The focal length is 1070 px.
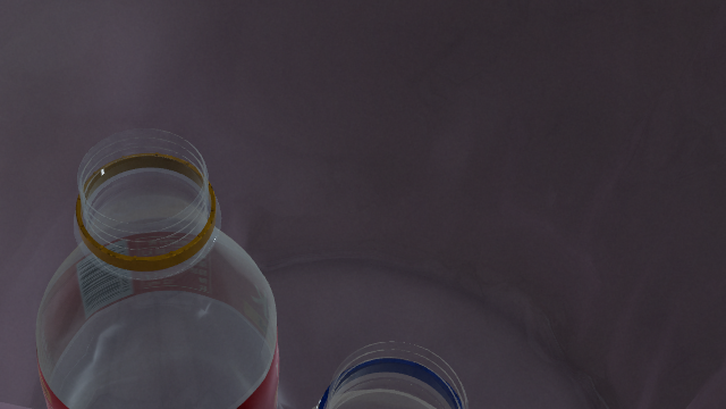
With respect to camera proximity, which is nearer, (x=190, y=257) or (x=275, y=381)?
(x=190, y=257)

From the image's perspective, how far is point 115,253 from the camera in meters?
0.222

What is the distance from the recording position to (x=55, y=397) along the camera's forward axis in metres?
0.257

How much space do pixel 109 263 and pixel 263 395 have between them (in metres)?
0.063

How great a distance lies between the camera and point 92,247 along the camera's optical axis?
8.83 inches

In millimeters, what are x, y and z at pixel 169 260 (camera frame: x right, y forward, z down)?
(-41, 224, 12)

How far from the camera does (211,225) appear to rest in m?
0.230

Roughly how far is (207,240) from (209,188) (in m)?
0.012

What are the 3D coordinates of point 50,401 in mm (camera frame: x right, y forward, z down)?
(-77, 262, 48)

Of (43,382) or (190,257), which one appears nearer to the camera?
(190,257)

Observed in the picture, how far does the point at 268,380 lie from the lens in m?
0.267

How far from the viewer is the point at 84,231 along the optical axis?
0.225 m

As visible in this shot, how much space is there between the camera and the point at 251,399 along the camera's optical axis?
0.860 ft

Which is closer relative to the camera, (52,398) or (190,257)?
(190,257)

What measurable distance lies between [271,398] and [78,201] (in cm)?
8.1

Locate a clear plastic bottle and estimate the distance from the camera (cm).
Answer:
[132, 330], 23.7 cm

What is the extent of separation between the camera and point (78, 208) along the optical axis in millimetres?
229
